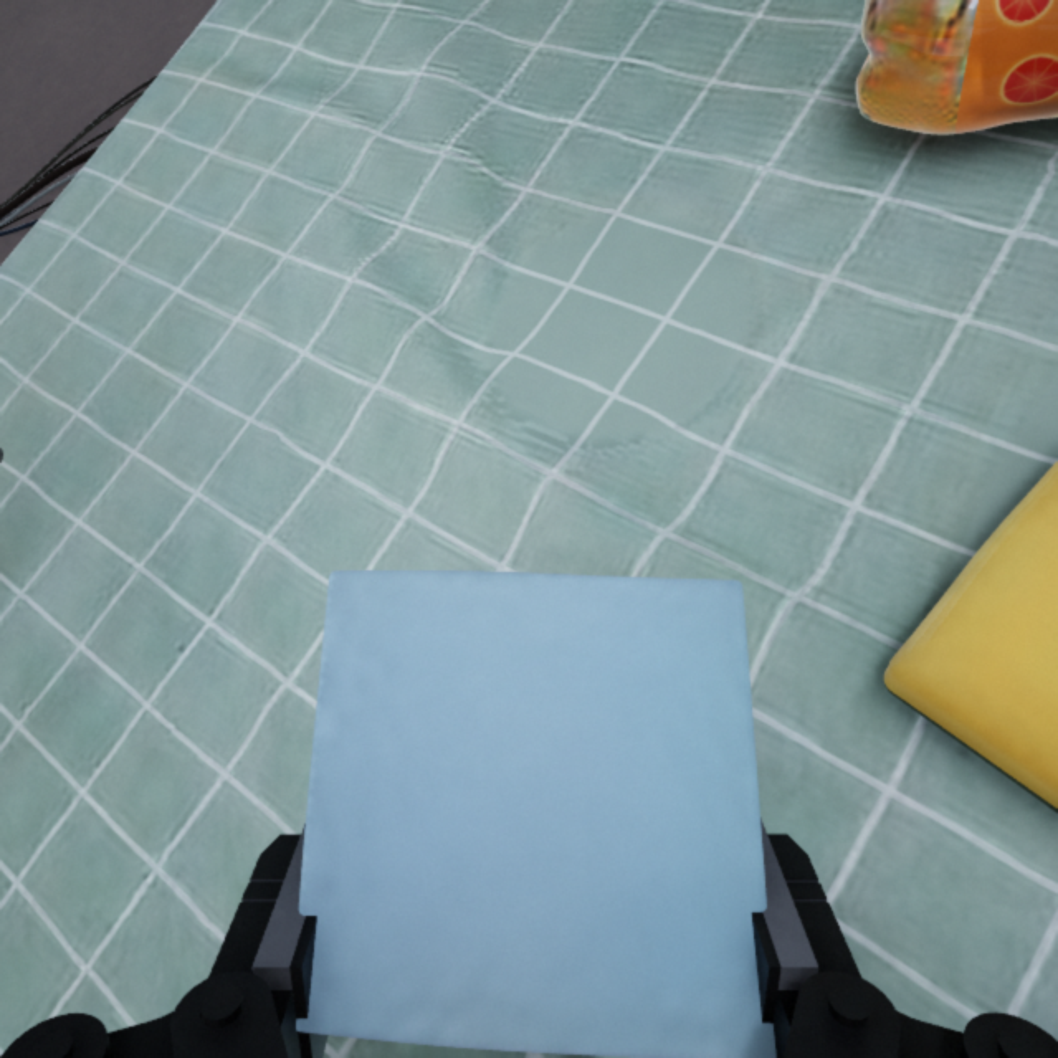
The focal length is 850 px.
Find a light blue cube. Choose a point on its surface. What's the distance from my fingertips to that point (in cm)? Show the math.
Where the fingertips would meet: at (533, 849), depth ~ 15.0 cm
Light blue cube: at (576, 916), depth ~ 12.2 cm
Forward = object depth - fingertip depth = 12.2 - 15.0 = -2.8 cm
Right of the fingertips ~ 0.6 cm
Down from the fingertips ~ -0.1 cm
Total distance = sqrt(forward**2 + right**2 + down**2) = sqrt((-2.8)**2 + 0.6**2 + (-0.1)**2) = 2.9 cm
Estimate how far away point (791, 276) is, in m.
0.315
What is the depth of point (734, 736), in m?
0.133
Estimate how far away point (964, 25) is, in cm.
26.8
